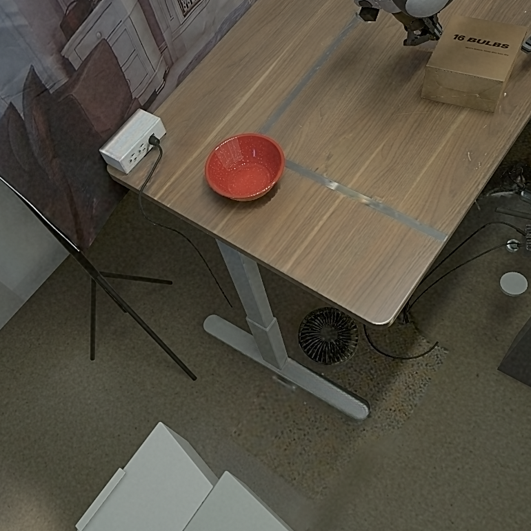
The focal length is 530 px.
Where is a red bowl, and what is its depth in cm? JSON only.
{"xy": [243, 173], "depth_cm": 112.8}
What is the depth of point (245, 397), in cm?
182.5
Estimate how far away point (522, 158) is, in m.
2.027
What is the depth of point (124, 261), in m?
2.158
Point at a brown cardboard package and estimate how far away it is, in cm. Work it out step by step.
Location: (456, 76)
Edge pixels: (464, 107), (482, 19)
Size in the image = √((482 − 464)² + (107 − 19)²) = 90 px
Physical size ≈ 17.6 cm
Distance from the camera = focal length × physical size / size in the image = 530 × 17.6 / 90 = 103.6 cm
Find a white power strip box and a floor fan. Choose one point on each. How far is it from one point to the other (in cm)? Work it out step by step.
White power strip box: at (127, 141), depth ≈ 116.5 cm
Floor fan: at (322, 338), depth ≈ 176.9 cm
Offset in the image plane ≈ 70.2 cm
Depth offset = 176.9 − 116.5 = 60.4 cm
Distance = √(offset in the image plane² + depth offset²) = √(70.2² + 60.4²) = 92.6 cm
